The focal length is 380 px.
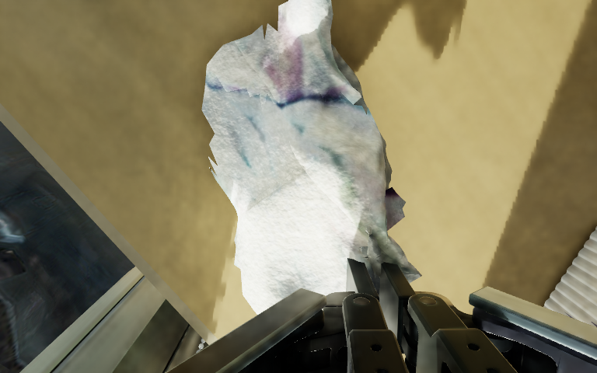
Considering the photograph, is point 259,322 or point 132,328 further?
point 132,328

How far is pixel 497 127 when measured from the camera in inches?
8.87

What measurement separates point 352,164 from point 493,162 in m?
0.12

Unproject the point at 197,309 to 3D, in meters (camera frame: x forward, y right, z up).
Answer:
(0.253, -0.066, -0.081)

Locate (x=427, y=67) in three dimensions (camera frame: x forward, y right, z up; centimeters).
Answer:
(21.9, 7.3, 6.8)

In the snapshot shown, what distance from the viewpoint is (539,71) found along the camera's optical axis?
219 millimetres

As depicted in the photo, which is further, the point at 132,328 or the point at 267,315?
the point at 132,328

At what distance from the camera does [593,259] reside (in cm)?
22.5

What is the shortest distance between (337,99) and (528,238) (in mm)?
155

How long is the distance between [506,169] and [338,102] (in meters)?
0.12

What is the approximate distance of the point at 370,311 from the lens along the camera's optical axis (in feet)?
0.38

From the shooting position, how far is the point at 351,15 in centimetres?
21.4

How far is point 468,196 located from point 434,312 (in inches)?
5.44

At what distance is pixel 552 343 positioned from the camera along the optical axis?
0.332 ft

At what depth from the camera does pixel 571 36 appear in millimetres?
214

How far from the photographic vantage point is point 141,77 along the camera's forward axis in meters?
0.22

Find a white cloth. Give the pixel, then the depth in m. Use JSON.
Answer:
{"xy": [282, 148], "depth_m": 0.175}

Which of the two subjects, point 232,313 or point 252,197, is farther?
point 232,313
